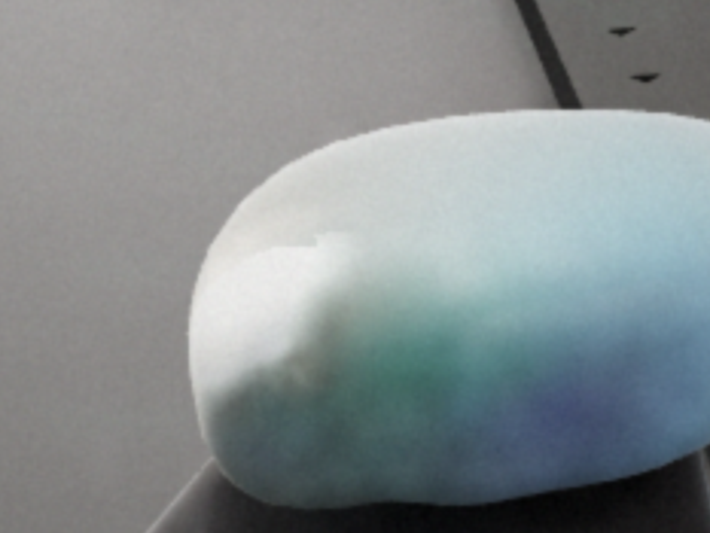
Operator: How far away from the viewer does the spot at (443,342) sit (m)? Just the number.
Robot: 0.271
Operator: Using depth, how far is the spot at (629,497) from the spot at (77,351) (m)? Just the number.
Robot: 0.154
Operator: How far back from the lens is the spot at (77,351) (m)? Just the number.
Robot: 0.433
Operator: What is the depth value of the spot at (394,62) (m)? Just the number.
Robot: 0.542
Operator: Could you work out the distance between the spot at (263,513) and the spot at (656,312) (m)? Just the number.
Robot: 0.051
